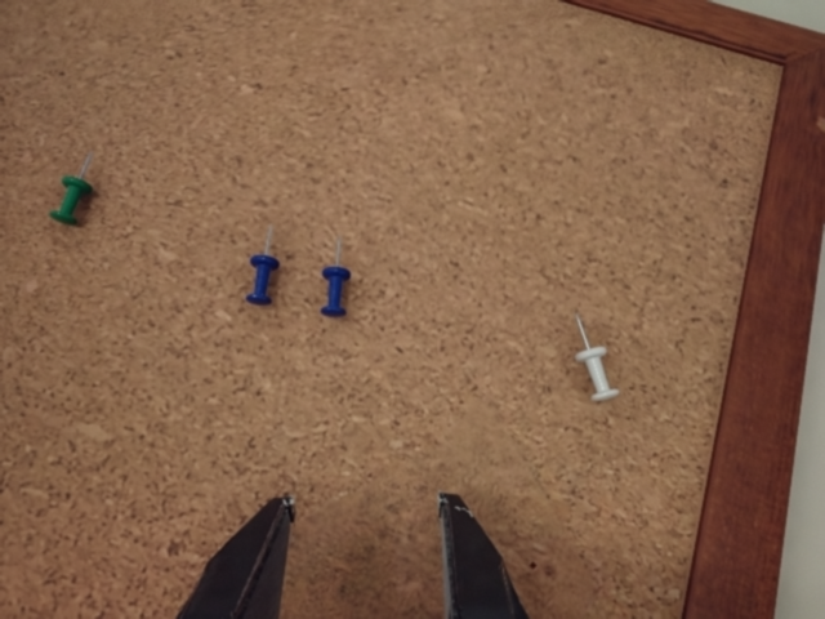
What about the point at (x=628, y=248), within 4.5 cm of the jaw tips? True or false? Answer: false
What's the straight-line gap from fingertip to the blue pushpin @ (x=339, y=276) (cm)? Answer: 6 cm
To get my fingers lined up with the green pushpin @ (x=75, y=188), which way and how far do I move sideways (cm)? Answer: 9 cm left
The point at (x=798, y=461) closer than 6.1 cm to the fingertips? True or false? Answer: false
